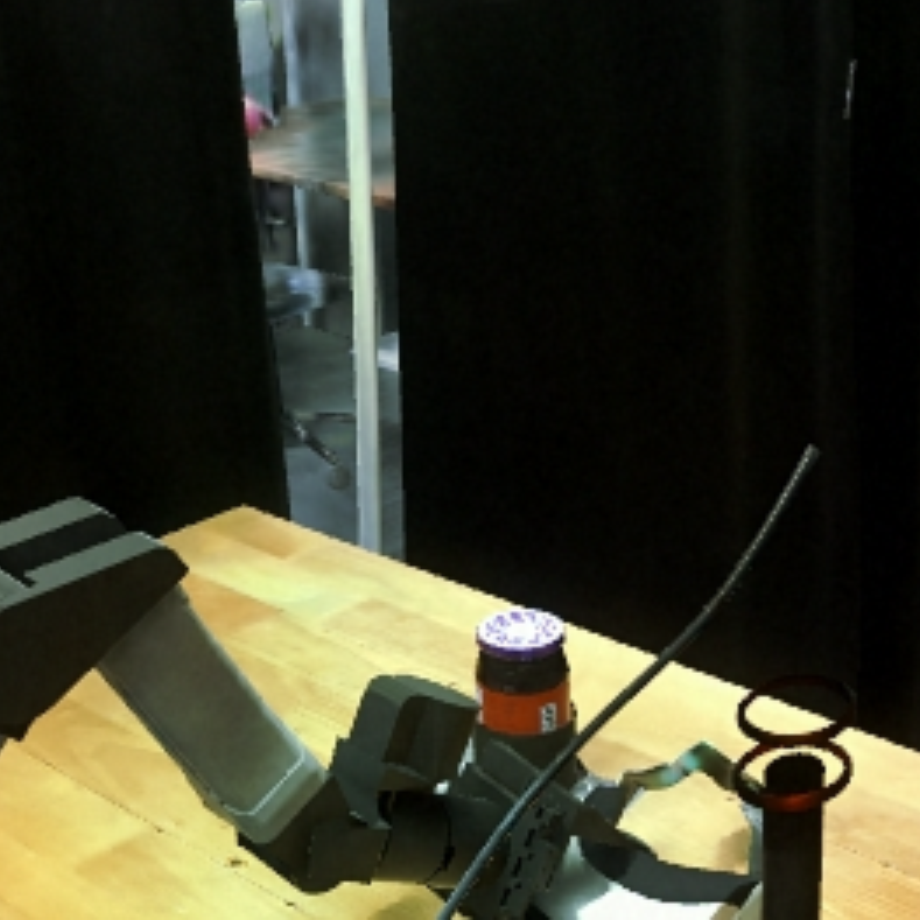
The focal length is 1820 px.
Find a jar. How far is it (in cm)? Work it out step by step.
Location: (533, 697)
Edge pixels: (475, 690), (570, 690)
Span in pixels = 570 - 475 = 95 px
Real span ≈ 7.0 cm
Depth = focal length × real span / span in pixels = 1820 × 7.0 / 95 = 134.1 cm
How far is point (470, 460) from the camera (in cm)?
203.6
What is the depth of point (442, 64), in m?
1.81
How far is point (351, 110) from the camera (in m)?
2.16
